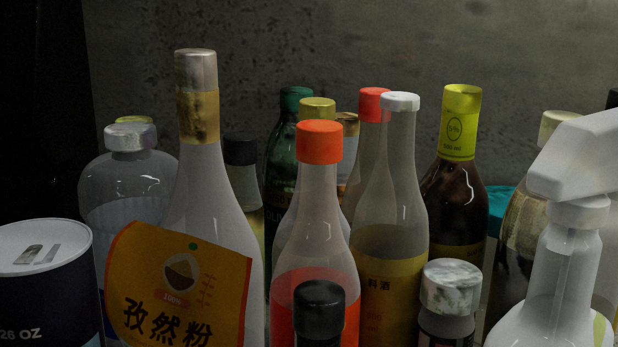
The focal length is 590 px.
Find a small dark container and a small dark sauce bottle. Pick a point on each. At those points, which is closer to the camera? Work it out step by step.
Small dark container: at (441, 319), depth ≈ 44.2 cm
Small dark sauce bottle: at (318, 298), depth ≈ 35.6 cm
Comparison: 35.6 < 44.2
Answer: small dark sauce bottle
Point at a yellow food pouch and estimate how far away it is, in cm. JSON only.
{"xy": [163, 288], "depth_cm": 43.0}
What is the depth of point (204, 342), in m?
0.417
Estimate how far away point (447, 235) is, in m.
0.470
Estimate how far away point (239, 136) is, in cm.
50.7
